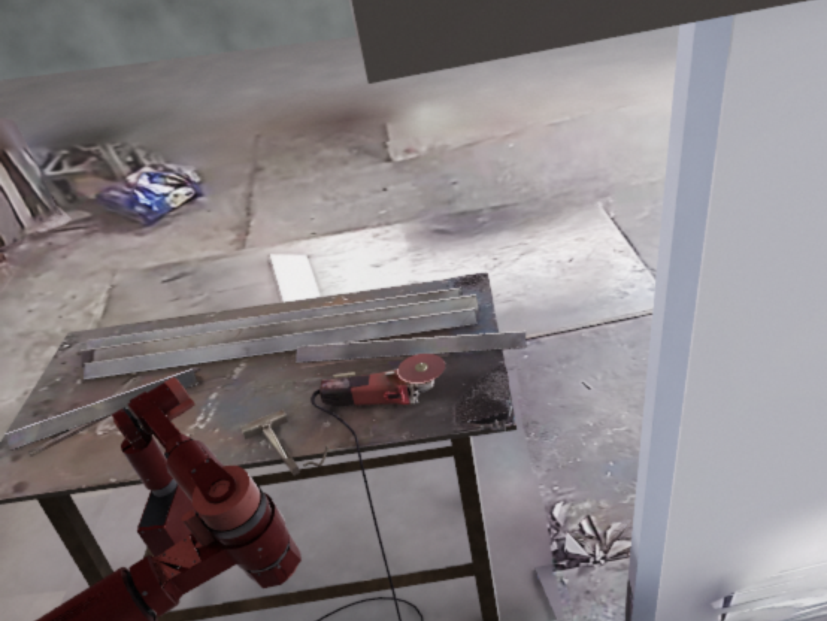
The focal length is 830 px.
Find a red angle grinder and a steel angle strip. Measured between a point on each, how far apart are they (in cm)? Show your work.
Red angle grinder: at (423, 366), depth ~ 184.3 cm
Steel angle strip: at (136, 351), depth ~ 214.0 cm
Gap in the image plane ~ 75.7 cm
Depth gap = 214.0 - 184.3 = 29.7 cm
Straight-line distance = sqrt(gap in the image plane**2 + depth gap**2) = sqrt(75.7**2 + 29.7**2) = 81.3 cm
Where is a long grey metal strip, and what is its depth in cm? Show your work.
Position in the image: (379, 350)
Edge pixels: (297, 354), (525, 339)
Size in the image = sqrt((525 - 297)**2 + (354 - 339)**2) = 228 px
Actual size ~ 56.2 cm
Distance = focal length * actual size / size in the image = 830 * 56.2 / 228 = 204.6 cm
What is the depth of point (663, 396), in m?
1.086
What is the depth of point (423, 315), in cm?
211.1
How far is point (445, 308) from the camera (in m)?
2.142
